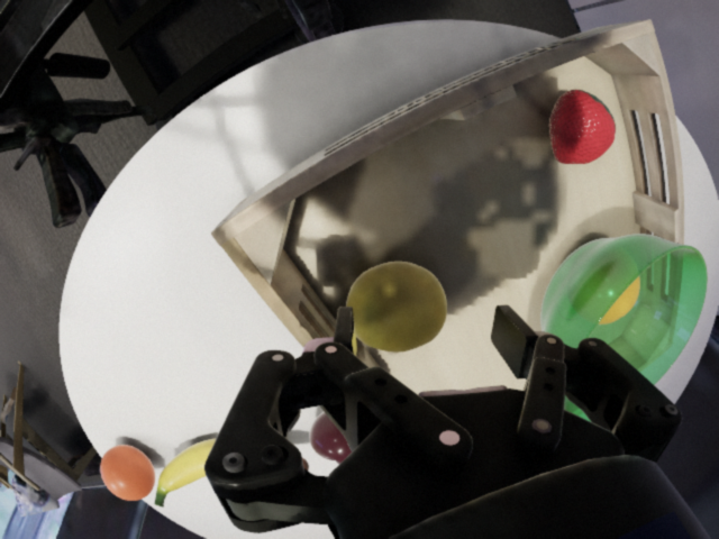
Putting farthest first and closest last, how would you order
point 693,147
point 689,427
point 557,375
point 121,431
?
1. point 689,427
2. point 121,431
3. point 693,147
4. point 557,375

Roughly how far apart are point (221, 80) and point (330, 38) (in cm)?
80.6

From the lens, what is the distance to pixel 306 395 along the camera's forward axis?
0.112 metres

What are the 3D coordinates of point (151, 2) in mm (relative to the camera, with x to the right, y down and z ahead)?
(-526, -674, 529)

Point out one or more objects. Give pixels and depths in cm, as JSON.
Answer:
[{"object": "yellow banana", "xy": [194, 456], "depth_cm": 26.6}, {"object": "orange", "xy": [136, 466], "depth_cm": 27.0}, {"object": "yellow lemon", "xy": [411, 312], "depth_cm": 17.1}, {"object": "red strawberry", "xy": [574, 122], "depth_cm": 14.7}]

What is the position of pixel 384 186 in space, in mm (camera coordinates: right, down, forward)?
(15, -49, 192)

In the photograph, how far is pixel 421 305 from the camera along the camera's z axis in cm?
17.3

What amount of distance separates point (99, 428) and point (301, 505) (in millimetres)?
409

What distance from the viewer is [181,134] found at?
170 millimetres

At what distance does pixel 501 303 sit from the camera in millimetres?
237

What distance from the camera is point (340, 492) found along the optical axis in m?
0.062

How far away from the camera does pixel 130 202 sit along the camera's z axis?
0.185 m

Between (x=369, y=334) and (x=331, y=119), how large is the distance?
4.81 inches

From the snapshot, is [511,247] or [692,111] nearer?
[511,247]

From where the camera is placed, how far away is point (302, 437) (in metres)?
0.299

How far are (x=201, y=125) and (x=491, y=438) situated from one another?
0.676 feet

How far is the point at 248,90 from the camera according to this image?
0.539 feet
